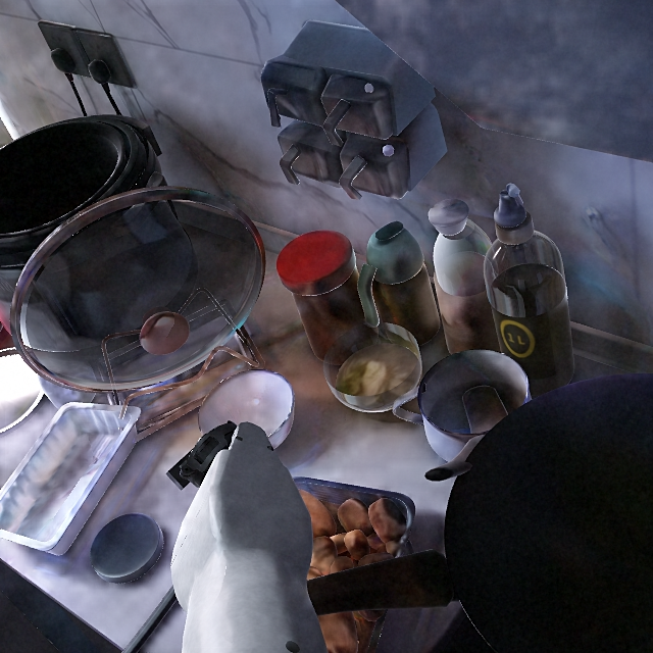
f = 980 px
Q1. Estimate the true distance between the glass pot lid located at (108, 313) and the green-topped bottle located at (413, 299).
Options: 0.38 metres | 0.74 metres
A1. 0.38 metres

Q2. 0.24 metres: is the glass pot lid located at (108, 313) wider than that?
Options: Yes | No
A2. Yes

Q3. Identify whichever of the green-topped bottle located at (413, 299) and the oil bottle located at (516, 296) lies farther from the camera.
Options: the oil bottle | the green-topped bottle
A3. the green-topped bottle

